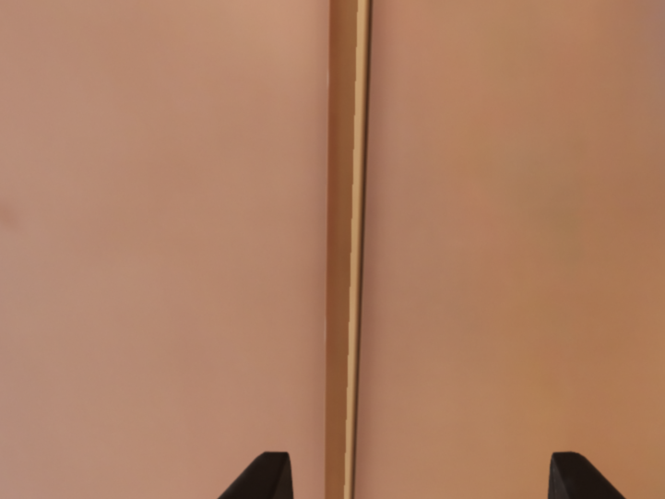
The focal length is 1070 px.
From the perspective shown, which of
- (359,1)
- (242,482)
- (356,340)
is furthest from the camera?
(356,340)

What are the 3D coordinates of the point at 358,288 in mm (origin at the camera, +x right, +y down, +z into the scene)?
(4, 5, 147)

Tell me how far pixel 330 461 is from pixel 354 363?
18 mm

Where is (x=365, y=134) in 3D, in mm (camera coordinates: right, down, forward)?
(4, -15, 136)

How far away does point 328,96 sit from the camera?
0.441 ft

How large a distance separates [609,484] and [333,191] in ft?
0.185

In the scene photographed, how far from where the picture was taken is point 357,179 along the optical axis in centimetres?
13.8

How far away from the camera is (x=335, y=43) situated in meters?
0.130

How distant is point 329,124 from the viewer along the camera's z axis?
0.445ft

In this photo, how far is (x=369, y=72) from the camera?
132 mm

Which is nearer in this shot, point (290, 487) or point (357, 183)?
point (290, 487)

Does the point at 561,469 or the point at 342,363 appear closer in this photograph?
the point at 561,469

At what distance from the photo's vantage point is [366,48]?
0.427 feet

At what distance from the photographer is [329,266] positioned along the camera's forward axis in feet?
0.477

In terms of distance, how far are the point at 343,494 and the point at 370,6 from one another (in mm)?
76

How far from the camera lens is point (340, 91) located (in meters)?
0.132

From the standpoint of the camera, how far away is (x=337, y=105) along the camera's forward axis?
0.437 feet

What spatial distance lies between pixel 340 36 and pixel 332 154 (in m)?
0.016

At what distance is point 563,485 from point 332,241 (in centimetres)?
5.4

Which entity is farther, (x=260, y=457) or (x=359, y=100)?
(x=359, y=100)

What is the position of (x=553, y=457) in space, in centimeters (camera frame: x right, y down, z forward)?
(2.2, 2.1, 10.7)

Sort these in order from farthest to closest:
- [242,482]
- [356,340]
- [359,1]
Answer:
[356,340] > [359,1] > [242,482]
